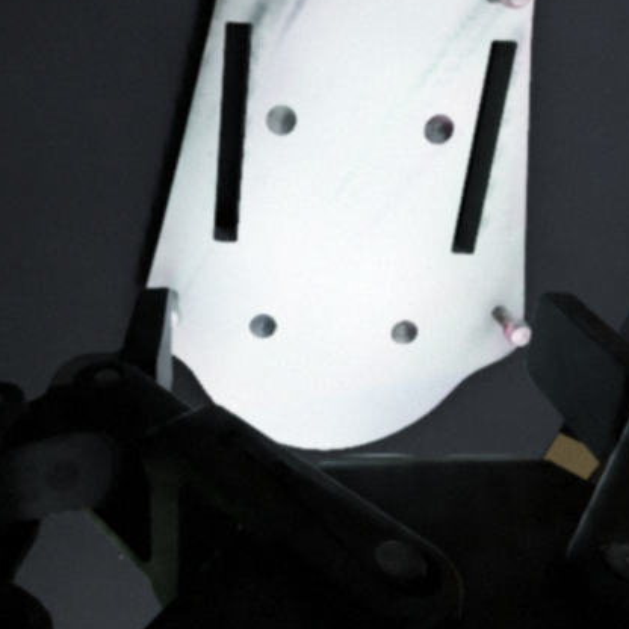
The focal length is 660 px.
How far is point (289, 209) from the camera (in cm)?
30.2
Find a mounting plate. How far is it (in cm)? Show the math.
Pixel: (333, 277)
Endpoints: (186, 127), (527, 144)
Apparent size = √((527 − 186)² + (144 − 127)²) = 341 px
Real size ≈ 15.1 cm
Distance = focal length × real size / apparent size = 660 × 15.1 / 341 = 29.2 cm
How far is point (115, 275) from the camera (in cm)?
33.4
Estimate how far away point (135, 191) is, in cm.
31.9
